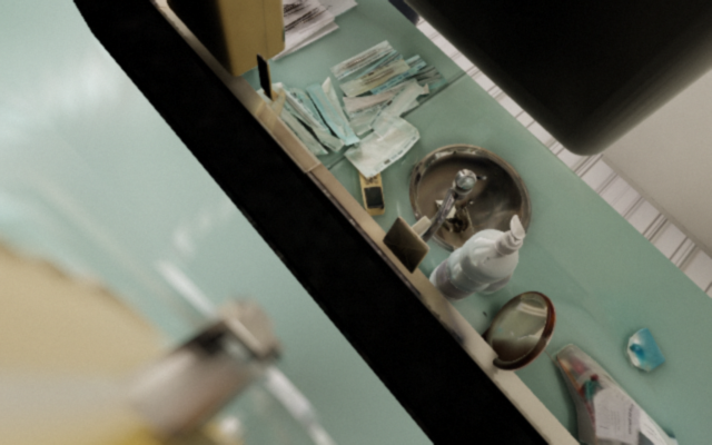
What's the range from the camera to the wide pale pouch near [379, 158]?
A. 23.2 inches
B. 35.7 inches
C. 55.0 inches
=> B.
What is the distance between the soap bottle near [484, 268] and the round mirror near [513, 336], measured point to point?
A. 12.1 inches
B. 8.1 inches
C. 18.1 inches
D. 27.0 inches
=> B.
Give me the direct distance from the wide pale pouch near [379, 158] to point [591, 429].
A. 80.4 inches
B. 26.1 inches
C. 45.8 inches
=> B.
